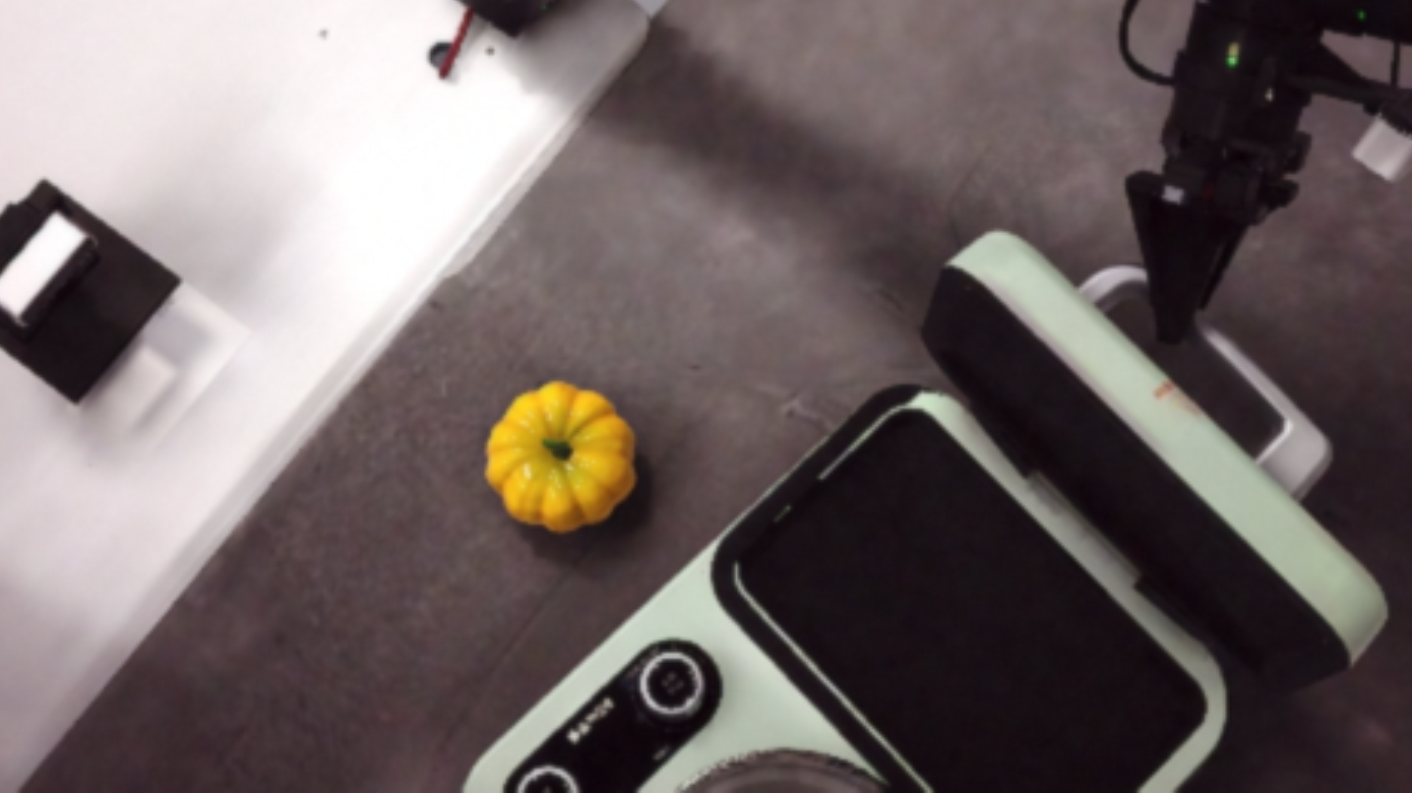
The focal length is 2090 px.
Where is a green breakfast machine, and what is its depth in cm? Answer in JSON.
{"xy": [855, 629], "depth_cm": 111.4}
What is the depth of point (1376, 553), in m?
1.179
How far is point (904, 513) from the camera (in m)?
1.136
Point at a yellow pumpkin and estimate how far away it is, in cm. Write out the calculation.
Position in the image: (556, 434)
Opposite edges: (509, 407), (612, 510)
Size in the image = √((612 − 509)² + (510 − 407)²) = 146 px
Real size ≈ 8.0 cm
Distance from the camera = focal length × real size / size in the image = 2090 × 8.0 / 146 = 114.5 cm
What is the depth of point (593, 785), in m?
1.076
